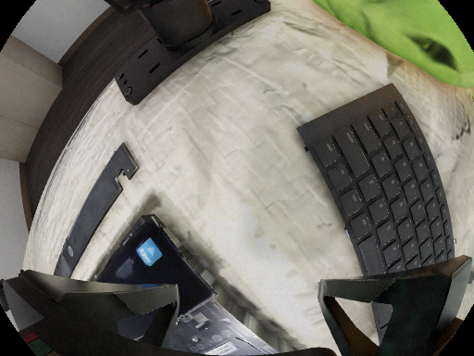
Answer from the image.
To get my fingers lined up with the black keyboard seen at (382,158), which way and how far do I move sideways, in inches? 4.2 in right
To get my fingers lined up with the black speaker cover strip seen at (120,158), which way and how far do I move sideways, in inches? 4.8 in left
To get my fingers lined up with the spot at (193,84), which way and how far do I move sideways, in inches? 1.9 in left
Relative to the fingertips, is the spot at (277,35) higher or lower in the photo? higher
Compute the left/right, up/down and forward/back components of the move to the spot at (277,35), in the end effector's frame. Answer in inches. 1.3 in right, then 8.6 in up, then 1.3 in forward
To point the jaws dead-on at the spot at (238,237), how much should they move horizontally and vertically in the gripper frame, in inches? 0.3 in left, then 1.1 in up
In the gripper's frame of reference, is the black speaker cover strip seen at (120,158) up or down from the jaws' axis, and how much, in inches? 3.7 in up
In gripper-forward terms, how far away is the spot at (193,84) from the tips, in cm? approx. 5.0 cm
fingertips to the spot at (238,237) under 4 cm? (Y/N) N
